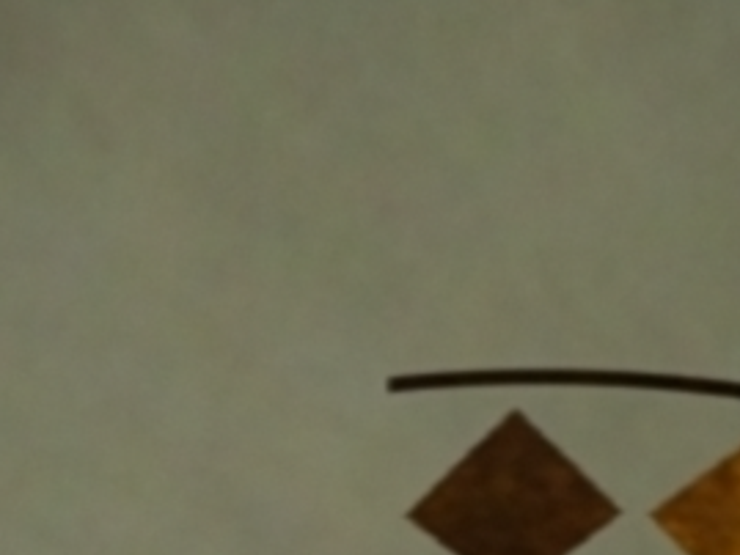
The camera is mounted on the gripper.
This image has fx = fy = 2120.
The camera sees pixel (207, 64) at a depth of 7.8 cm.
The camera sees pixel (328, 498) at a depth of 9.1 cm.
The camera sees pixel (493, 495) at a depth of 9.2 cm.
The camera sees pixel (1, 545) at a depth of 8.6 cm.
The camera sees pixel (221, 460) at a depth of 8.9 cm.
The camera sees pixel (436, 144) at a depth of 8.2 cm.
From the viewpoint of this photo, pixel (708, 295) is 8.5 cm away.
